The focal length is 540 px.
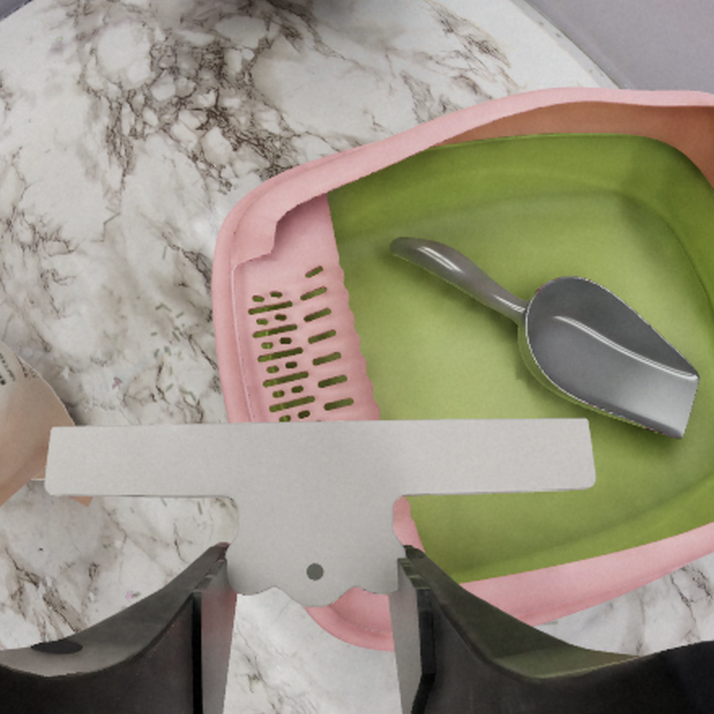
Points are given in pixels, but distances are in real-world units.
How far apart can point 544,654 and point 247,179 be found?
15.60 inches

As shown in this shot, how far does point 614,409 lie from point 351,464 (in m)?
0.282

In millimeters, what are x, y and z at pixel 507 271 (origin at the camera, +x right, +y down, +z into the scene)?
(109, -63, 378)

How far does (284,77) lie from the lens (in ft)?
1.396

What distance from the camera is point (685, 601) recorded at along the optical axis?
1.067 ft

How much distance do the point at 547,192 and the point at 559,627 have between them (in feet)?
1.027

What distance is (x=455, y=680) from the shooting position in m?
0.077

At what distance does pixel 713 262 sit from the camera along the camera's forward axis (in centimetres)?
34.4

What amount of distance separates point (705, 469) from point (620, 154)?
9.33 inches

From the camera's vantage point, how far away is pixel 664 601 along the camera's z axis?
32.6 centimetres

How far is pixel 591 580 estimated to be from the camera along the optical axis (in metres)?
0.211

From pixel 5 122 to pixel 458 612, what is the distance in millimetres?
571

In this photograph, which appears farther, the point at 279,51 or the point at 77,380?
the point at 279,51

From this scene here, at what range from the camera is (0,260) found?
384mm

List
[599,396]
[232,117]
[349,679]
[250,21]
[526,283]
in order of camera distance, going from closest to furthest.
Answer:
[349,679] → [599,396] → [526,283] → [232,117] → [250,21]

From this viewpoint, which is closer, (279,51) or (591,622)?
(591,622)

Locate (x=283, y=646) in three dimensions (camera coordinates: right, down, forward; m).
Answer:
(-0.047, 0.191, 0.317)

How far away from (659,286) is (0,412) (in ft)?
1.508

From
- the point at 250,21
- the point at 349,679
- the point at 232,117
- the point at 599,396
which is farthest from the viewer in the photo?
the point at 250,21

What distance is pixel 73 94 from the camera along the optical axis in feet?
1.399

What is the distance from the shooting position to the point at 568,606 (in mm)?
246

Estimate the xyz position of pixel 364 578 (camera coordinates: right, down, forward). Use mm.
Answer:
(2, 52, 119)

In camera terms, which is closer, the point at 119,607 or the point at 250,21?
the point at 119,607
